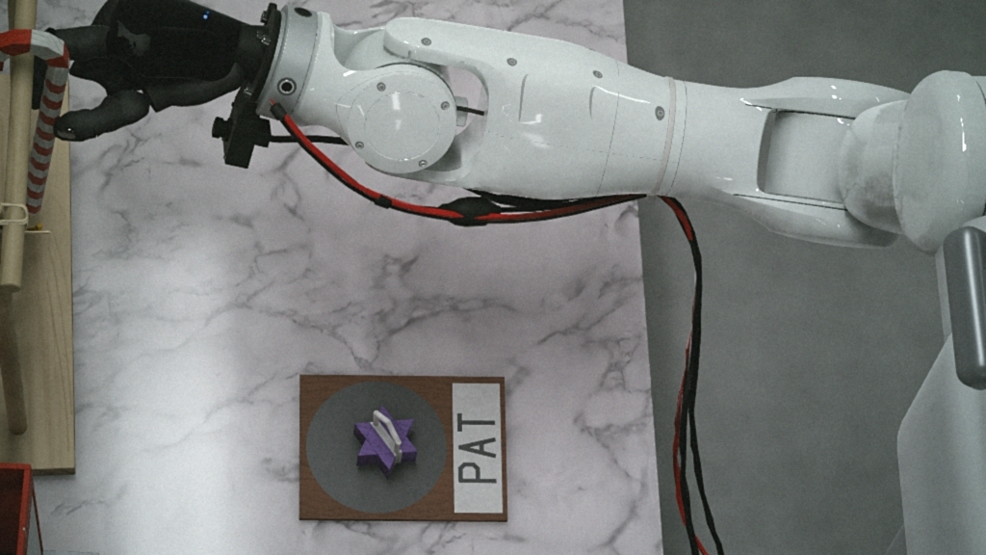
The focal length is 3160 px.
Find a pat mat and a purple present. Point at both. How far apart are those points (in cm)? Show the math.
Pat mat: pixel (448, 466), depth: about 238.0 cm
Purple present: pixel (385, 450), depth: about 235.7 cm
Difference across the image: about 4.8 cm
Depth difference = 238.0 - 235.7 = 2.3 cm
Distance = sqrt(difference across the image^2 + depth difference^2) = sqrt(4.8^2 + 2.3^2) = 5.3 cm
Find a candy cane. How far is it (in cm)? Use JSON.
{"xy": [51, 97], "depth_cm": 212.0}
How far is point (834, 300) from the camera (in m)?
3.28
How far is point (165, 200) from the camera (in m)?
2.45
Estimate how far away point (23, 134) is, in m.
2.06
